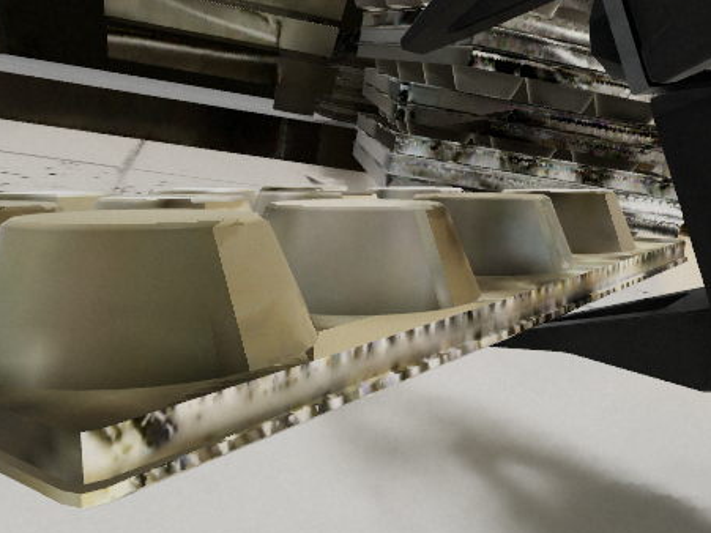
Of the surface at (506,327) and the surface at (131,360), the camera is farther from the surface at (506,327).
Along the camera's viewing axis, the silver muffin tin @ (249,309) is 5.3 in out.
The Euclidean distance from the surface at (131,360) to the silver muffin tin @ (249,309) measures 0.9 in.
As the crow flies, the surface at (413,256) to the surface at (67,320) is 3.7 in.
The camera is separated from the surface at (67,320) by 4.8 in.
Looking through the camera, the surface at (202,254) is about 5.2 in away.
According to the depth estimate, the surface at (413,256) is 7.4 in from the camera.
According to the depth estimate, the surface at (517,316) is 7.8 in from the camera.
